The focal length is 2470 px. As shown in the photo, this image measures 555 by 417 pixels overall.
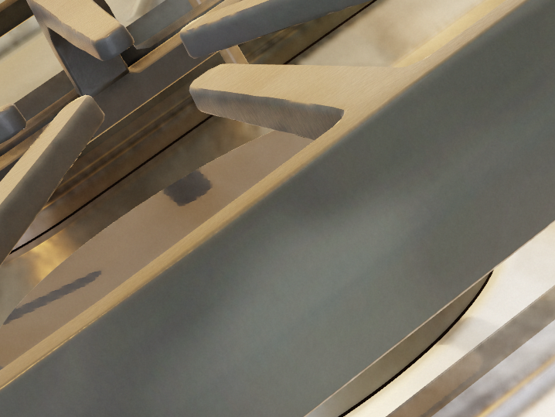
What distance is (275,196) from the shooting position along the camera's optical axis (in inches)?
11.53

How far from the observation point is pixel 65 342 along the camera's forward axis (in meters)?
0.284

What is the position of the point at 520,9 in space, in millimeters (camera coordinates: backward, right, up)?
(-306, 30, 25)

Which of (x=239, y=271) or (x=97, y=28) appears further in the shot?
(x=97, y=28)

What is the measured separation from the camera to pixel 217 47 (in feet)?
1.354

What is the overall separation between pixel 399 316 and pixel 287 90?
0.053m

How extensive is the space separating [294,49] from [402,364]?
10.74 inches

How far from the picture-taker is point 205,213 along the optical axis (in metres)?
0.451

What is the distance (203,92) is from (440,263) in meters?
0.082

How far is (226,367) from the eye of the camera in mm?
284

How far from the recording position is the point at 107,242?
18.57 inches

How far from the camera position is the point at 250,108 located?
34.8 centimetres

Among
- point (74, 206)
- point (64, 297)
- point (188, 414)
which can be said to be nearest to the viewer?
point (188, 414)

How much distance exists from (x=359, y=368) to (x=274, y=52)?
38.6cm

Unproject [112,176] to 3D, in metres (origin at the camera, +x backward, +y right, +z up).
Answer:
(-0.654, -0.044, 0.008)

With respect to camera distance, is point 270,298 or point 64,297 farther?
point 64,297

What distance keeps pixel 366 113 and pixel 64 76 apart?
41.3 centimetres

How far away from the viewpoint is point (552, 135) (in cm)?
30.1

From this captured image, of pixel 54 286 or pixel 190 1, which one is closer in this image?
pixel 54 286

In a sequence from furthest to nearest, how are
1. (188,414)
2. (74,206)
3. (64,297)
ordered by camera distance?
(74,206) > (64,297) > (188,414)

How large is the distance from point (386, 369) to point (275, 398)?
4.89 inches

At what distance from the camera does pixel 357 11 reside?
26.82 inches

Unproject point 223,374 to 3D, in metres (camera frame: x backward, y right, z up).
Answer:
(-0.284, -0.006, -0.019)
